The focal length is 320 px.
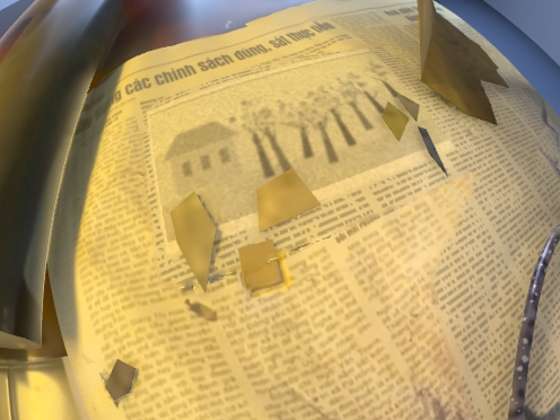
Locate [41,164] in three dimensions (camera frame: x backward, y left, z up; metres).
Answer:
(-0.124, 0.119, 0.022)

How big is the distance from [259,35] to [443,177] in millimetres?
177

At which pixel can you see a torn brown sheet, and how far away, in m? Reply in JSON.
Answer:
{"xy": [462, 71], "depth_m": 0.204}

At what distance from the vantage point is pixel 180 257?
0.13 m

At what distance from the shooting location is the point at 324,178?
5.90 inches

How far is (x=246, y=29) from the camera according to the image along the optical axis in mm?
236

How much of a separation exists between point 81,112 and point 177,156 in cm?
10.9

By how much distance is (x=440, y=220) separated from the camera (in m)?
0.14

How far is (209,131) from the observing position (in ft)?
0.53

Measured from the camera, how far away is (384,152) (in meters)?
0.16

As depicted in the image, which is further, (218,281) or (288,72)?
(288,72)

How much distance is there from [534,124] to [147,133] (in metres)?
0.28

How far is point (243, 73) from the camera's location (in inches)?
7.37

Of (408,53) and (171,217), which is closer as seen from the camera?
(171,217)

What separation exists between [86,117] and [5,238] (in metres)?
0.12

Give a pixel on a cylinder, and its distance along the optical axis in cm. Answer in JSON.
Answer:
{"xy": [36, 68], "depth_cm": 12.7}

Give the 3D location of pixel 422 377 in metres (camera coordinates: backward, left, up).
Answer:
(-0.110, -0.059, -0.071)

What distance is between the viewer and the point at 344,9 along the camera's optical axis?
10.43 inches
